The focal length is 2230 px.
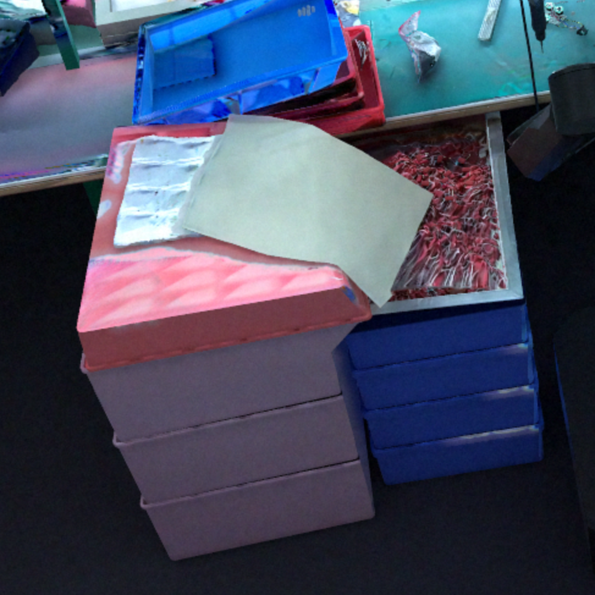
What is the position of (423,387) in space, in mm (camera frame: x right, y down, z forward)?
(267, 192, 4720)

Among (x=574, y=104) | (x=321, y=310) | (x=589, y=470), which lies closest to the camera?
(x=574, y=104)

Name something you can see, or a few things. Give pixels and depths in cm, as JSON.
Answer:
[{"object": "aluminium heat sink bar", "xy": [494, 7], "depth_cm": 478.5}, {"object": "stacked plastic crates", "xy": [254, 374], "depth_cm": 446.2}, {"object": "cardboard sheet", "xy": [259, 164], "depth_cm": 446.0}, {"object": "white plastic tray", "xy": [172, 189], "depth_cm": 443.7}]

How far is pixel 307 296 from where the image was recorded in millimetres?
4269

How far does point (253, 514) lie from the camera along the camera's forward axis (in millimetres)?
4899

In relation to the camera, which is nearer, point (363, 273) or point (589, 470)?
point (363, 273)

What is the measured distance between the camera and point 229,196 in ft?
14.465

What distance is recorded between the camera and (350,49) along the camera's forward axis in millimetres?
4690

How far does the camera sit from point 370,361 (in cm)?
462.1

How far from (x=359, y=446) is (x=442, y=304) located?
1.772 ft

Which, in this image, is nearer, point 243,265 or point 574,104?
point 574,104

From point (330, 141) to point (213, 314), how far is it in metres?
0.476

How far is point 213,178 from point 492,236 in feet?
1.927

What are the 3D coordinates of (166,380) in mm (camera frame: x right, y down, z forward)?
(-261, 166, 4434)

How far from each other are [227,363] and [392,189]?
0.487 metres

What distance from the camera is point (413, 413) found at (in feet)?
15.737

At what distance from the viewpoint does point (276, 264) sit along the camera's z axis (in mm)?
4312

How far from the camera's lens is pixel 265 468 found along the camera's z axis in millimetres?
4755
